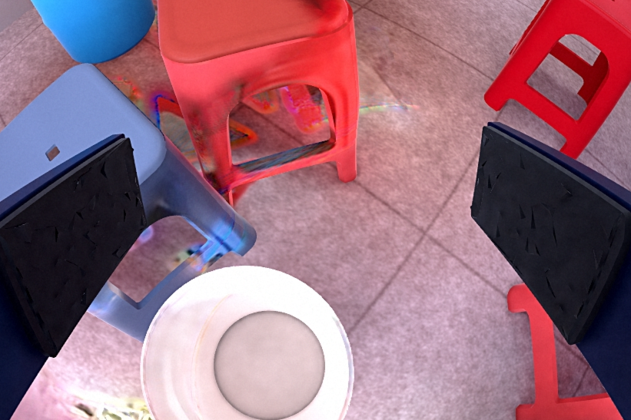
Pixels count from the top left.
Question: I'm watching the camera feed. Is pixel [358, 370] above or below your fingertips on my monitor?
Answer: In the photo, pixel [358, 370] is below the fingertips.

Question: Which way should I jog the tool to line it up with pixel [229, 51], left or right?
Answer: For pixel [229, 51], it's left.

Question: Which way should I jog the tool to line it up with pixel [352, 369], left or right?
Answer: For pixel [352, 369], it's right.

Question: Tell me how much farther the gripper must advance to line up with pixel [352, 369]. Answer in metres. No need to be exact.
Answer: Looks like 0.22 metres.

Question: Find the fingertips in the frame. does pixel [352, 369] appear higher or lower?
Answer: Pixel [352, 369] is lower in the frame.

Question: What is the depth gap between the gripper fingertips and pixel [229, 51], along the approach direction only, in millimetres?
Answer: 429 millimetres ahead.

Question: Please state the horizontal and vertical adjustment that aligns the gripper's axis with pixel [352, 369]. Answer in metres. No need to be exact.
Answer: The gripper should go 0.07 metres right and 0.34 metres down.

